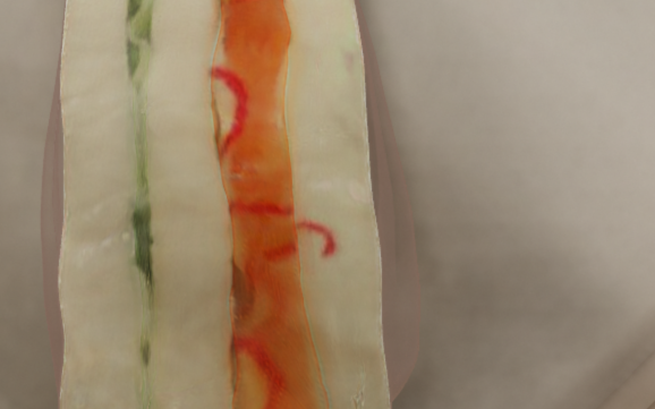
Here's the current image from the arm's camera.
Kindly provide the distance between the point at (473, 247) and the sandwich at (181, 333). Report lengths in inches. 4.0in
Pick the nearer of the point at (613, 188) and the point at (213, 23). the point at (213, 23)
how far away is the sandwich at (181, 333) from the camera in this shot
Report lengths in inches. 6.9in
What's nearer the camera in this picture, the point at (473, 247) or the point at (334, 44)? the point at (334, 44)
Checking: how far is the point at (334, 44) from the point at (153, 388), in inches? 2.5in
